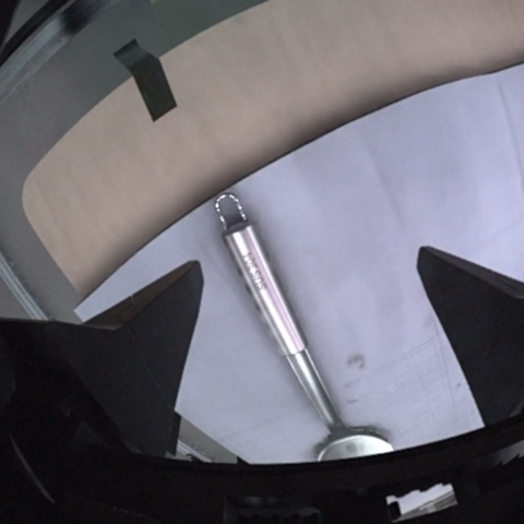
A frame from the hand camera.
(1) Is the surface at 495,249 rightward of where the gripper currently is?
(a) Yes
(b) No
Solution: (a)
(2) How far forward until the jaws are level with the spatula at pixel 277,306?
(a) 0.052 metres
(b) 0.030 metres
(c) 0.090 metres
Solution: (a)
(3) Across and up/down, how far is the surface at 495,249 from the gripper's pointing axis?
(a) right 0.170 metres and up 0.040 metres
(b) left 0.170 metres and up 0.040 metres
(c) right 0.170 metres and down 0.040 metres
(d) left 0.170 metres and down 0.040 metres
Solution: (c)
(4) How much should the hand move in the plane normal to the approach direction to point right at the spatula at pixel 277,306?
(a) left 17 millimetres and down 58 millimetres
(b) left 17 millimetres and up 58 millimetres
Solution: (a)
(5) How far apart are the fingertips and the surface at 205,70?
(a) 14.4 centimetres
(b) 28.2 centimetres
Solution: (a)
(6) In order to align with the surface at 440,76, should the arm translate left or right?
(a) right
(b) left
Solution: (a)
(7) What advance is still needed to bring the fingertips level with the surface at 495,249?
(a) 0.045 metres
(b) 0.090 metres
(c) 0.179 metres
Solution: (b)
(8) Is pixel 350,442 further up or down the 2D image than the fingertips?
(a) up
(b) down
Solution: (b)
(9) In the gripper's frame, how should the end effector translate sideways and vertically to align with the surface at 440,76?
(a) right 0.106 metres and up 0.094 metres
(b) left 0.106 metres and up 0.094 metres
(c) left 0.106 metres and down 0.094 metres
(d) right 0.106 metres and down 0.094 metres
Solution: (a)
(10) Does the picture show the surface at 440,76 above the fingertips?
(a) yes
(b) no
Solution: (a)
